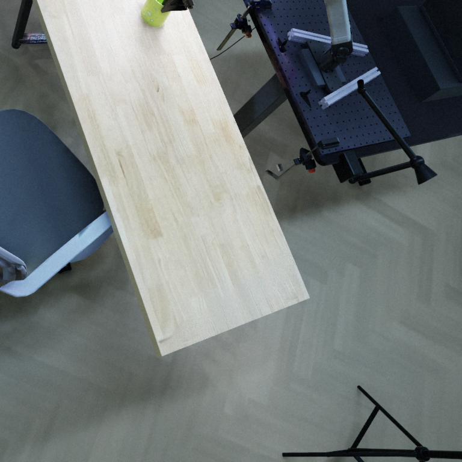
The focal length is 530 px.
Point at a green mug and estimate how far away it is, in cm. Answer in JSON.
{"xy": [147, 14], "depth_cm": 163.8}
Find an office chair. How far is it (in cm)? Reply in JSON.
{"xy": [21, 221], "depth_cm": 154.7}
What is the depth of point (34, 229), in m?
1.553
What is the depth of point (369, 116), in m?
1.836
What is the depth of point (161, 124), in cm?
155.9
